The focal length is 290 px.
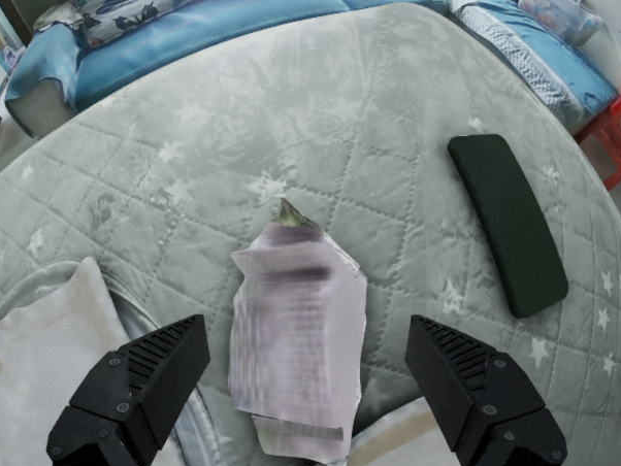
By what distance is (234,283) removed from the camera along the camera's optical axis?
0.614 ft

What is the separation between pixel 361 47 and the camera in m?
0.282

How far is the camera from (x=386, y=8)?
0.326 m

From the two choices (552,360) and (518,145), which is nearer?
(552,360)

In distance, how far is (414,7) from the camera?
0.333 metres

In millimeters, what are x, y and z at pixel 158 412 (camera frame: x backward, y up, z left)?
(-79, -62, 52)

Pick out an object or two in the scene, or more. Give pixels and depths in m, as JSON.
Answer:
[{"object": "dark green phone", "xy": [479, 159], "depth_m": 0.211}, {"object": "crumpled plastic packet", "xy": [298, 261], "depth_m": 0.145}, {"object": "red stool", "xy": [616, 110], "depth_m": 0.745}]

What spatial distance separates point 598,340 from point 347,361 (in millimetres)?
244

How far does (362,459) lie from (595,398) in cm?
22.1

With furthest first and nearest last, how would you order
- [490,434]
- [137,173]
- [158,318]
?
[137,173] → [158,318] → [490,434]

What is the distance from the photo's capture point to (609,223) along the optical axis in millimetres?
203

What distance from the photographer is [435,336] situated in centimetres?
11.4

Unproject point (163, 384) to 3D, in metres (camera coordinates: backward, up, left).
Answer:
(-0.086, -0.054, 0.052)

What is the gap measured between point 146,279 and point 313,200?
5.25 inches

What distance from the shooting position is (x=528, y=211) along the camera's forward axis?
0.635ft

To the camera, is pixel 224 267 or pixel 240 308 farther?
pixel 224 267

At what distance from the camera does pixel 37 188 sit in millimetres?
220

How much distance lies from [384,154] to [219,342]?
184 millimetres
